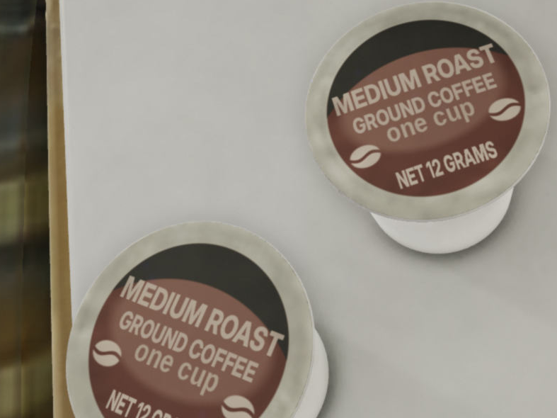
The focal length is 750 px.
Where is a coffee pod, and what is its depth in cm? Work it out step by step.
Location: (230, 312)
Opposite edges: (72, 412), (307, 296)
Size in the image = √((307 − 72)² + (412 − 296)²) = 262 px
True size ≈ 5.0 cm
Depth = focal length × true size / size in the image = 750 × 5.0 / 262 = 14.3 cm
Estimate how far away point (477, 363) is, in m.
0.176
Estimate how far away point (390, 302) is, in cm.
18.5
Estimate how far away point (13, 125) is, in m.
0.300
